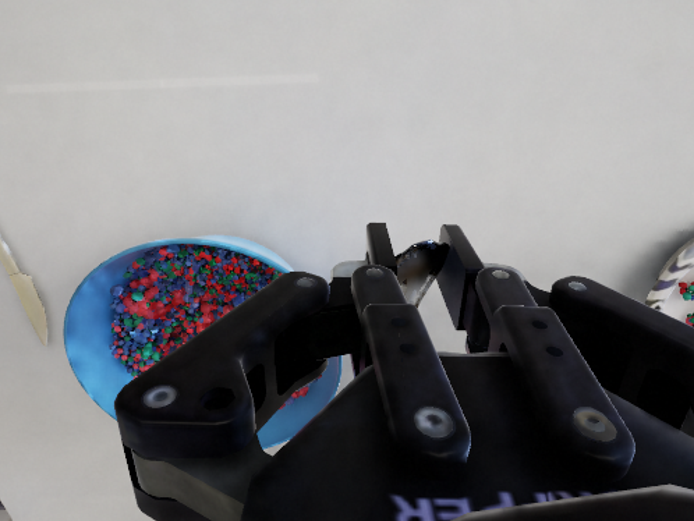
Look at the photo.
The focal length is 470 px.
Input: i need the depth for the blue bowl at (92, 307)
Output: About 30.3 centimetres
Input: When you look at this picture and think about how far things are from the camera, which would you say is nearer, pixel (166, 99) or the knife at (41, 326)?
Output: Pixel (166, 99)
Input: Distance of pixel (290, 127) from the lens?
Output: About 29.8 centimetres
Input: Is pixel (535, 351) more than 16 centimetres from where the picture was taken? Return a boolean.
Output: False
